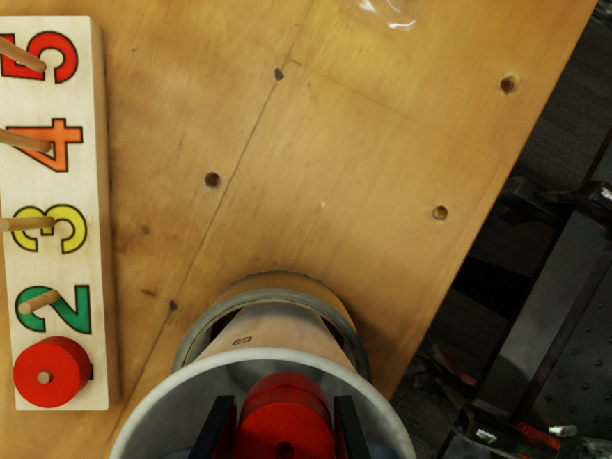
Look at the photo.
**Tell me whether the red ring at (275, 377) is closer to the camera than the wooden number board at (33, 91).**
yes

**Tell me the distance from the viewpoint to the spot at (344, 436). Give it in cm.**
11.3 cm

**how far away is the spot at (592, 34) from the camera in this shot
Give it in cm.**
102.6 cm

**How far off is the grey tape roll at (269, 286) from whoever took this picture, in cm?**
16.2 cm

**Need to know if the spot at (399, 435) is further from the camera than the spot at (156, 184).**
no

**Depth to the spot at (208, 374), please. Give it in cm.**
17.3 cm

